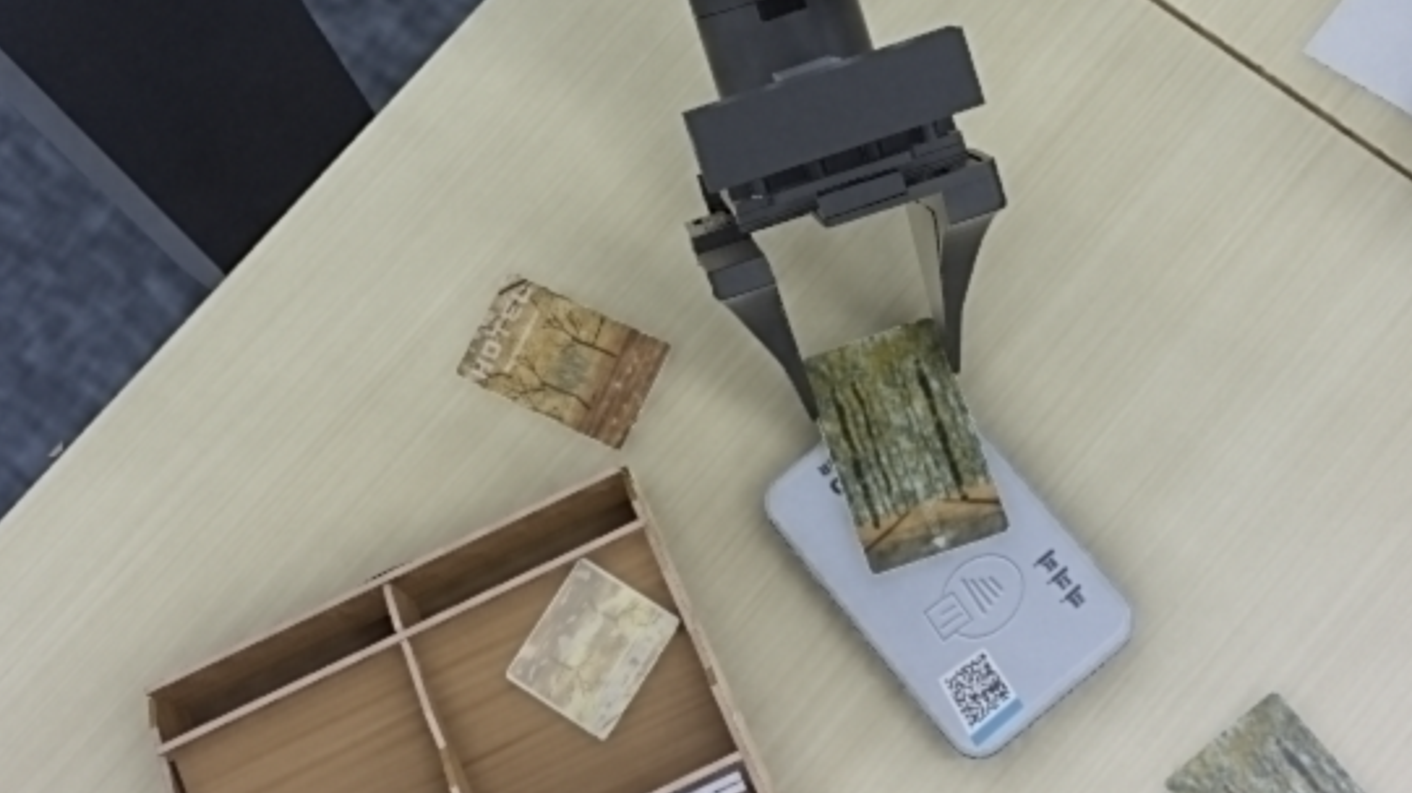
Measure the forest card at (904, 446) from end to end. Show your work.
Real size ≈ 8.6 cm
Edge pixels: (866, 336), (942, 554)
Size in the image = √((942 − 866)² + (554 − 336)²) = 231 px
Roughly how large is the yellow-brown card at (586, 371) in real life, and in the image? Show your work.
Real size ≈ 7.3 cm
Edge pixels: (480, 321), (646, 399)
Size in the image = √((646 − 480)² + (399 − 321)²) = 183 px
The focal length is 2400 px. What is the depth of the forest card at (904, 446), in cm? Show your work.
Distance from the camera = focal length × real size / size in the image = 2400 × 8.6 / 231 = 89.4 cm
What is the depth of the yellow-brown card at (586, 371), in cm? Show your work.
Distance from the camera = focal length × real size / size in the image = 2400 × 7.3 / 183 = 95.7 cm
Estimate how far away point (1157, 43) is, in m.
0.95
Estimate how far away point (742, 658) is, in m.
0.89
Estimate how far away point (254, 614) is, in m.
0.92
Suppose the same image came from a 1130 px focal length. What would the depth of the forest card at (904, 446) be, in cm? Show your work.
Distance from the camera = focal length × real size / size in the image = 1130 × 8.6 / 231 = 42.1 cm
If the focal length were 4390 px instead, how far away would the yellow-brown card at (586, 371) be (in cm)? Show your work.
Distance from the camera = focal length × real size / size in the image = 4390 × 7.3 / 183 = 175.1 cm
